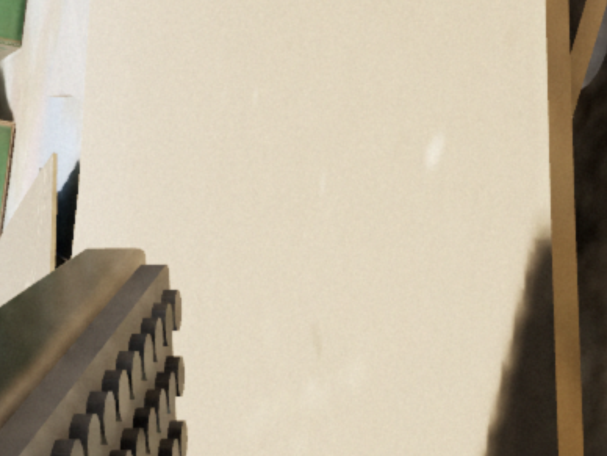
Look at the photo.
(1) Can you tell me which is farther away, the surface at (432, 191) or the surface at (271, 118)? Answer in JSON.
Solution: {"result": "surface at (271, 118)"}
(2) How far into the scene is the surface at (218, 137), counting from the camera? (Unit: centimeters) Answer in JSON.
Solution: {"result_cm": 20.3}
(3) Pick the farther one: the surface at (74, 65) or the surface at (506, 102). Answer in JSON.
Solution: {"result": "surface at (74, 65)"}
(4) Range to the surface at (368, 448)? (Unit: centimeters) Answer in JSON.
Solution: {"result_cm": 14.4}
(5) Camera-to-surface at (312, 65) range? (Unit: centimeters) Answer in JSON.
Solution: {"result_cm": 17.4}
